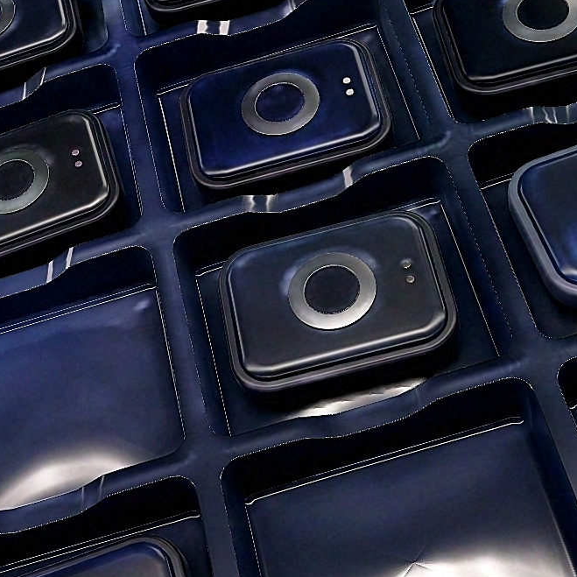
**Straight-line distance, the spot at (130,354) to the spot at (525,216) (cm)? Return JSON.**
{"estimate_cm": 9.7}

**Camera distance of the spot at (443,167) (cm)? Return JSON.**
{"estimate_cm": 28.1}

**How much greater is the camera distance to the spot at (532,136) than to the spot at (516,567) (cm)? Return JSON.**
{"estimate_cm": 4.2}

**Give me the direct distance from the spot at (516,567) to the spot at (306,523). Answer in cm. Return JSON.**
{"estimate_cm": 4.4}

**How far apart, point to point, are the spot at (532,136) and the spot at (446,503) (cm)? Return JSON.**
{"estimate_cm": 9.0}

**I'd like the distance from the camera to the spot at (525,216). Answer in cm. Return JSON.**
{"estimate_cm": 27.2}

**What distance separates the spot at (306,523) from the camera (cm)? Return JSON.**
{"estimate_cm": 25.5}

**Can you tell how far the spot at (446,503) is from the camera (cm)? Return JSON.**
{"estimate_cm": 25.0}

